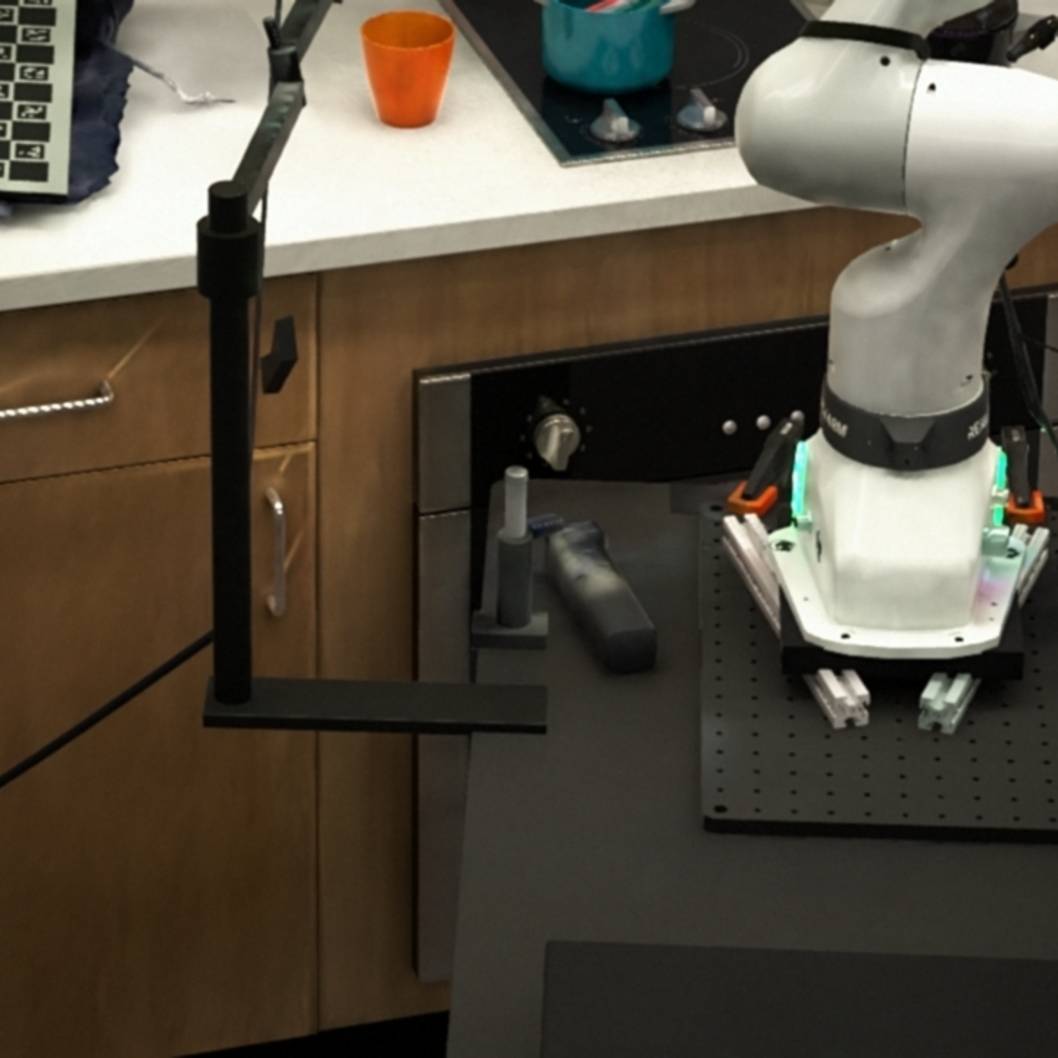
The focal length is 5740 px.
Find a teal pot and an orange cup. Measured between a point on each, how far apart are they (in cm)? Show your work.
Teal pot: at (578, 37), depth ≈ 476.5 cm
Orange cup: at (403, 94), depth ≈ 472.4 cm
Offset across the image ≈ 15.4 cm
Depth offset = 476.5 − 472.4 = 4.1 cm
Distance = √(offset across the image² + depth offset²) = √(15.4² + 4.1²) = 15.9 cm
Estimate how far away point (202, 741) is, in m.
4.780
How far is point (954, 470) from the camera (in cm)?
408.3
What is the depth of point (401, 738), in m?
4.839
